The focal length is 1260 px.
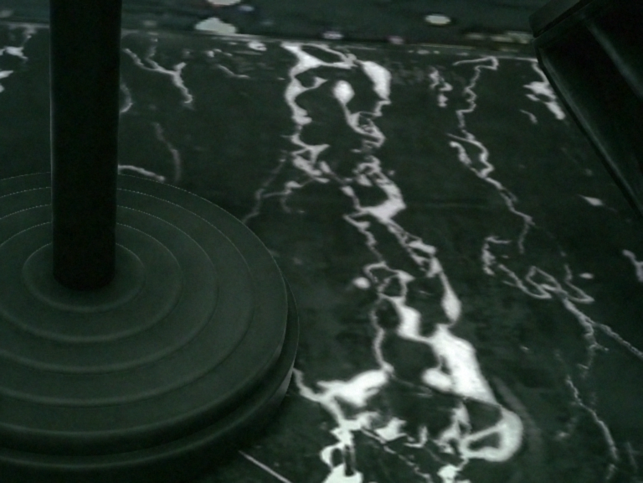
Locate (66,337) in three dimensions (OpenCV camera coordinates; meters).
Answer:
(-0.062, 0.023, 0.304)

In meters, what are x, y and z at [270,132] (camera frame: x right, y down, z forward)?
(-0.018, -0.037, 0.432)

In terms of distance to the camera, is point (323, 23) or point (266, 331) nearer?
point (266, 331)

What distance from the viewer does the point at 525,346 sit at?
0.359 metres

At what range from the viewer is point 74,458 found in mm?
287

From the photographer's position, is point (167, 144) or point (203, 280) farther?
point (167, 144)

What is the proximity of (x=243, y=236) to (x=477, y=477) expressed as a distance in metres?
0.093

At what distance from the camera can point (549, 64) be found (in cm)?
34.4

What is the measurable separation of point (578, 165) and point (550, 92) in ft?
0.164

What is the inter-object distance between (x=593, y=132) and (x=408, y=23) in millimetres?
191

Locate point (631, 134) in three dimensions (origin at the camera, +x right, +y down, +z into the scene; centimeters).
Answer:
(8.5, -2.9, 34.7)

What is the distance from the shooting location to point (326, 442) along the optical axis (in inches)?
12.55

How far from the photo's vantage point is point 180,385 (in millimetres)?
300

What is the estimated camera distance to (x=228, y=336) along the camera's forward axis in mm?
315

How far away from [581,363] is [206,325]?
0.111m

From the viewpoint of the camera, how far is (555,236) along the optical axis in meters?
0.405

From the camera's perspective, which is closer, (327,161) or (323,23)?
(327,161)

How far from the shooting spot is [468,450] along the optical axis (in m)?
0.323

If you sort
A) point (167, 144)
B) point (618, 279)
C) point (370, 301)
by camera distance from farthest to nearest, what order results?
point (167, 144)
point (618, 279)
point (370, 301)

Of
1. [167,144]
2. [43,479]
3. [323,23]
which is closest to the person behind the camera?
[43,479]

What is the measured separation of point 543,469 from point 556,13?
119mm

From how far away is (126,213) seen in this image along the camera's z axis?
349 mm

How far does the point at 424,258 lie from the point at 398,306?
26 mm
